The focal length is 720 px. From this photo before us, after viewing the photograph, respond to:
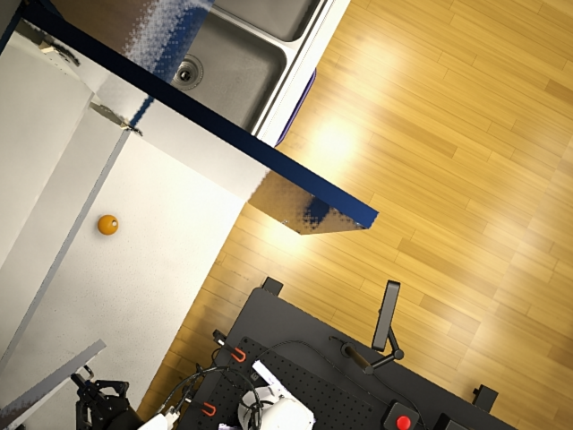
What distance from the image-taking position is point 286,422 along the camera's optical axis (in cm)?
173.5

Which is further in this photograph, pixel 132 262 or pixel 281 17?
pixel 281 17

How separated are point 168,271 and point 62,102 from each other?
1028 mm

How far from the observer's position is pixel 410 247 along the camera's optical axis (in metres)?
3.072

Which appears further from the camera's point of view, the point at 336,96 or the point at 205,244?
the point at 336,96

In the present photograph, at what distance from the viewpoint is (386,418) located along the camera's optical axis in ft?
7.047

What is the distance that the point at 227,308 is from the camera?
3010 millimetres

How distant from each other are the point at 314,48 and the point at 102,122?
2.933 ft

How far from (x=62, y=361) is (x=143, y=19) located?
4.269 feet

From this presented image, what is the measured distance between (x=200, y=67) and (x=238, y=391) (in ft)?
3.354

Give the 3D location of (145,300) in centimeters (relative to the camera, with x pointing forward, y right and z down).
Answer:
(213.3, -41.9, 25.4)

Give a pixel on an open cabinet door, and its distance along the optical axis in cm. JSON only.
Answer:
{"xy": [183, 127], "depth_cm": 86.7}

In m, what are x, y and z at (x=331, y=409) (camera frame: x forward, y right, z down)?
(2.170, 0.137, 0.588)

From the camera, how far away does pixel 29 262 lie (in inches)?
58.41

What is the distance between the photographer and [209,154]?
1.014 metres

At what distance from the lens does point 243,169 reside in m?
0.942

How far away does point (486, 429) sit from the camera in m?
2.210

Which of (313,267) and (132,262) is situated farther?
(313,267)
